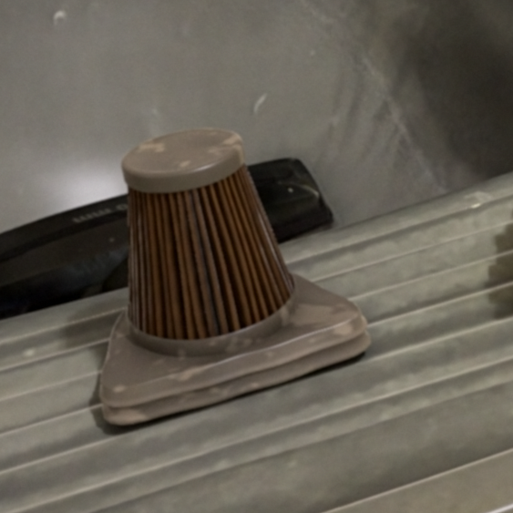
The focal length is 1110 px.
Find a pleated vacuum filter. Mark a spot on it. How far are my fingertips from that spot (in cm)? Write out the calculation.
Where the fingertips would meet: pixel (223, 35), depth ≈ 8.1 cm
Pleated vacuum filter: pixel (191, 309), depth ≈ 42.2 cm
Forward = object depth − fingertip depth = 42.2 − 8.1 = 34.1 cm
Right of the fingertips ≈ -0.9 cm
Down from the fingertips ≈ 7.1 cm
Straight-line distance = √(forward² + right² + down²) = √(34.1² + (-0.9)² + 7.1²) = 34.8 cm
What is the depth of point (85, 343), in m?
0.49
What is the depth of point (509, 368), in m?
0.41
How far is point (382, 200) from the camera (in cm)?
70.1
